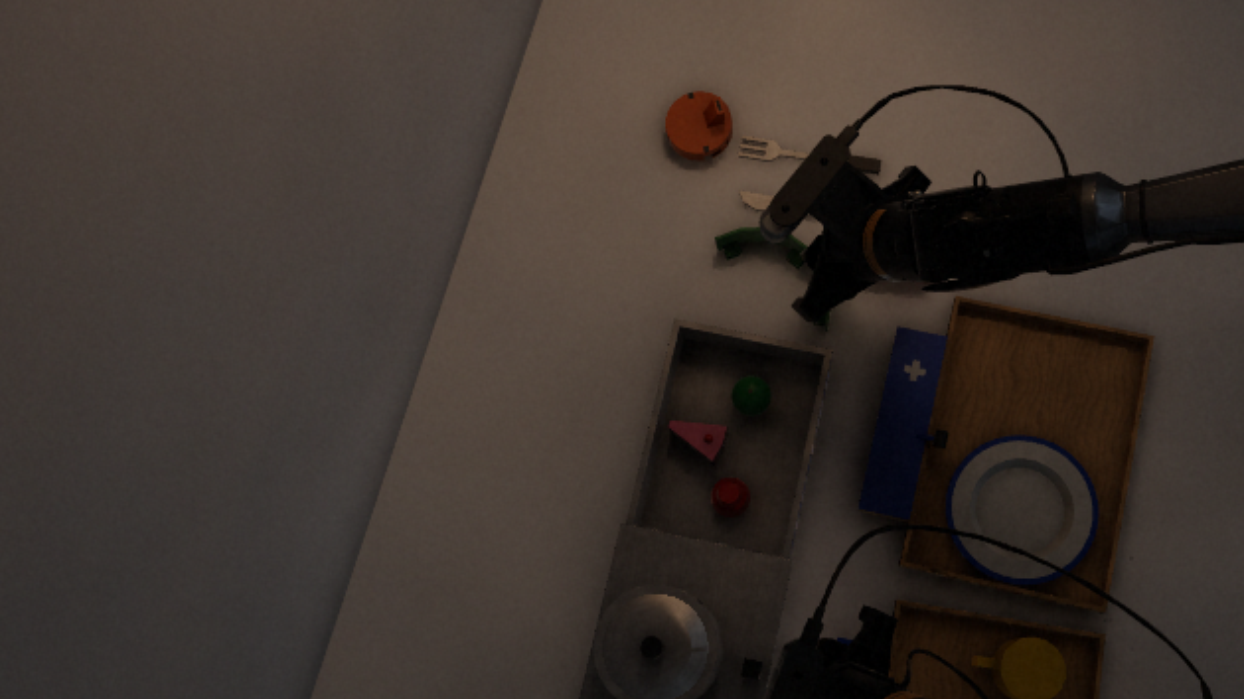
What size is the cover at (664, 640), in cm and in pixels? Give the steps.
Real span ~ 9.3 cm
Edge pixels: (612, 693), (700, 604)
Apparent span = sqrt((700 - 612)**2 + (693 - 604)**2) = 125 px
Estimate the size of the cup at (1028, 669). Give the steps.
Real span ~ 5.3 cm
Edge pixels: (1002, 645), (1055, 694)
Apparent span = sqrt((1055 - 1002)**2 + (694 - 645)**2) = 72 px
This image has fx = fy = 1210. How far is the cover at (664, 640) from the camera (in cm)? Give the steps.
Depth = focal length * real span / apparent span = 1210 * 9.3 / 125 = 90.0 cm
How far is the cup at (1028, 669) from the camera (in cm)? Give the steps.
Depth = focal length * real span / apparent span = 1210 * 5.3 / 72 = 89.1 cm
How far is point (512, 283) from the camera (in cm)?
109.1
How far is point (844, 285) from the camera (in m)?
0.932
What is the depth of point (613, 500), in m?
1.044
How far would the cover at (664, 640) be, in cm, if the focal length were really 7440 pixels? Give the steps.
Depth = focal length * real span / apparent span = 7440 * 9.3 / 125 = 553.5 cm
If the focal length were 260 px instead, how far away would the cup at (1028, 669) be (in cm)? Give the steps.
Depth = focal length * real span / apparent span = 260 * 5.3 / 72 = 19.1 cm
